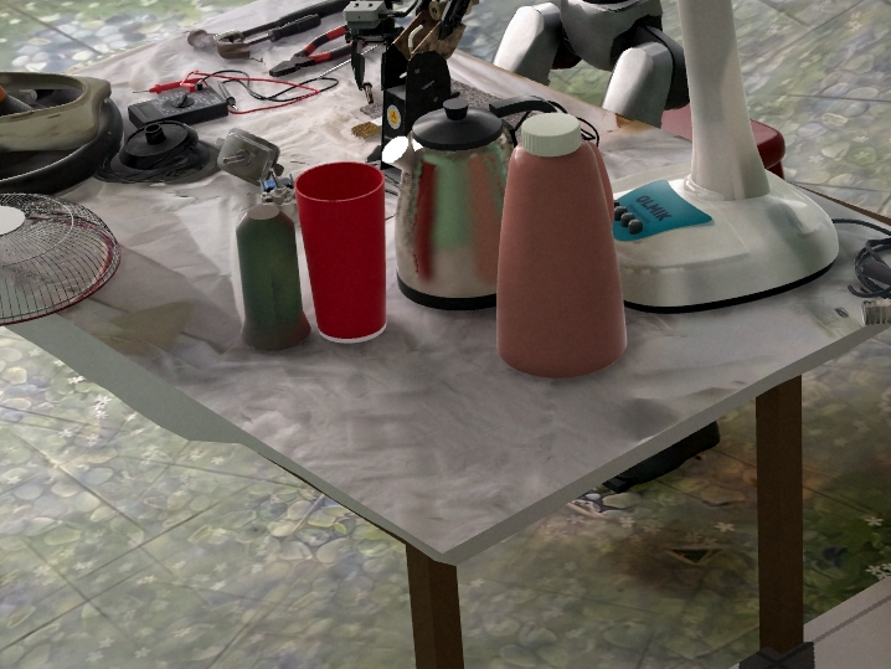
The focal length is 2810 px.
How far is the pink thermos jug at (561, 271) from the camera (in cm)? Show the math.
Actual size ≈ 27.3 cm
Edge pixels: (561, 155), (561, 378)
Apparent size = 378 − 155 = 223 px
Distance from the camera = focal length × actual size / apparent size = 2810 × 27.3 / 223 = 344.0 cm
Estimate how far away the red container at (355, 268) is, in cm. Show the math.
Actual size ≈ 22.1 cm
Edge pixels: (338, 161), (343, 342)
Apparent size = √((343 − 338)² + (342 − 161)²) = 181 px
Distance from the camera = focal length × actual size / apparent size = 2810 × 22.1 / 181 = 343.1 cm
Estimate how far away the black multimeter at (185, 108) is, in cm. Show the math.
Actual size ≈ 13.8 cm
Edge pixels: (131, 122), (224, 99)
Apparent size = √((224 − 131)² + (122 − 99)²) = 96 px
Distance from the camera = focal length × actual size / apparent size = 2810 × 13.8 / 96 = 403.9 cm
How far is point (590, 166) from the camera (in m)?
3.240
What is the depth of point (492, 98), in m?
4.033
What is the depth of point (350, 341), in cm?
344.3
